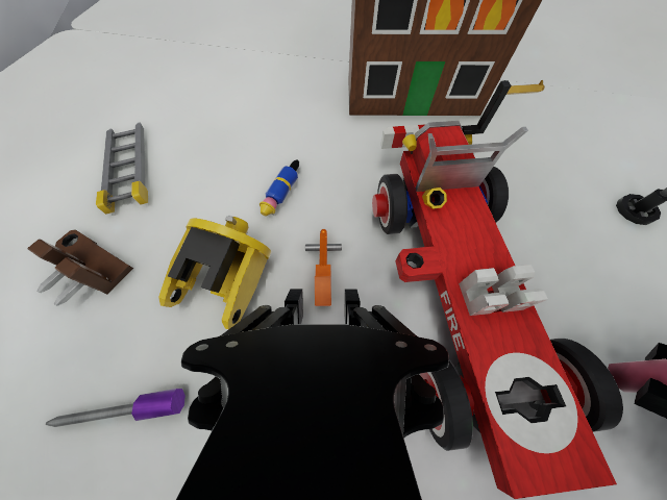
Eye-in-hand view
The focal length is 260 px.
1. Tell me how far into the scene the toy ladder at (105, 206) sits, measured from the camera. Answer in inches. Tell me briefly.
Approximately 9.1 in.
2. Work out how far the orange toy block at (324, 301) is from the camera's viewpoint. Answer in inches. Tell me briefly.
Depth: 7.5 in.
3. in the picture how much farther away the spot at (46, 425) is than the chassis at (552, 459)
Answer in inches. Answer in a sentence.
It's 1.7 in farther away.
